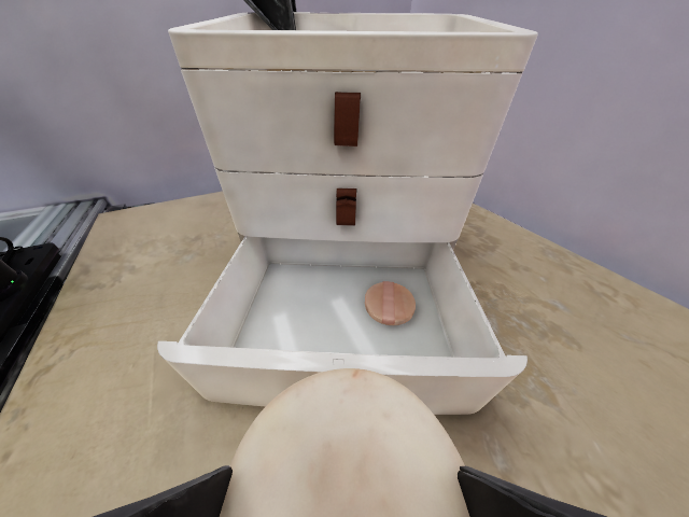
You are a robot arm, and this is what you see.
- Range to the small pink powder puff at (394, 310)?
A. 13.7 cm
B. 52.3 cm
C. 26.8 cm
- C.
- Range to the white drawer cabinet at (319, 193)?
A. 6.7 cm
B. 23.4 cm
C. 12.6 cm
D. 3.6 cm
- B.
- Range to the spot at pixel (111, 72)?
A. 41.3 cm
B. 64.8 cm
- A.
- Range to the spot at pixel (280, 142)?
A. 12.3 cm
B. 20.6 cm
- B.
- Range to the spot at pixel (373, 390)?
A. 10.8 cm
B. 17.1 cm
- A.
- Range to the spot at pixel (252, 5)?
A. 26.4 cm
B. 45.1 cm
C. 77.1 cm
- A.
